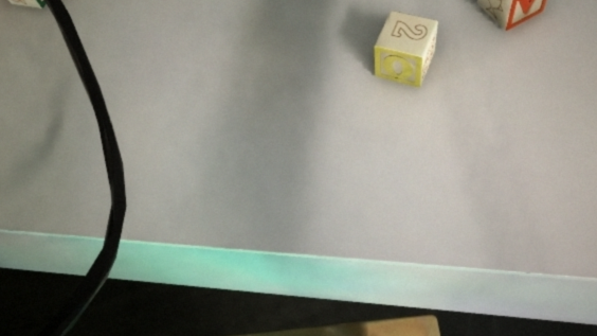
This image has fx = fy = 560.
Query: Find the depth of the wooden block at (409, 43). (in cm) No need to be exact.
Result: 33
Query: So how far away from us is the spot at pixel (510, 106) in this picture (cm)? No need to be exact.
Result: 34
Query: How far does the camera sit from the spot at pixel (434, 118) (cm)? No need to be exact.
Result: 34
